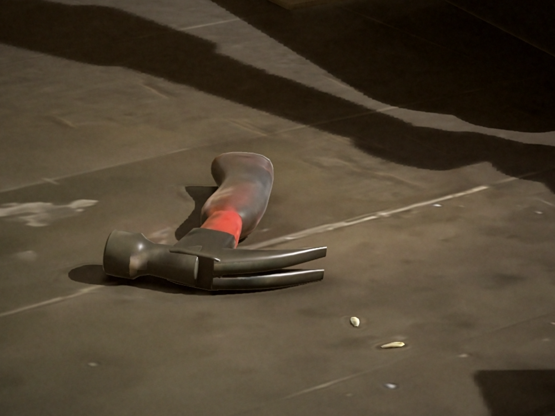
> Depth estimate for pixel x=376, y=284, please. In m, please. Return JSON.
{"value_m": 1.32}
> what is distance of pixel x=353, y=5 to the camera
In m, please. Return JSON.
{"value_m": 1.88}
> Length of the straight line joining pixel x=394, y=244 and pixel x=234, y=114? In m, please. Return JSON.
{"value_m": 0.26}
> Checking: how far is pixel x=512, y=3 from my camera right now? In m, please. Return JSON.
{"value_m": 1.63}
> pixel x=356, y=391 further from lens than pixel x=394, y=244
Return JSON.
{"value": false}
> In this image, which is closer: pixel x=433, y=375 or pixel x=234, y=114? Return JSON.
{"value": "pixel x=433, y=375"}
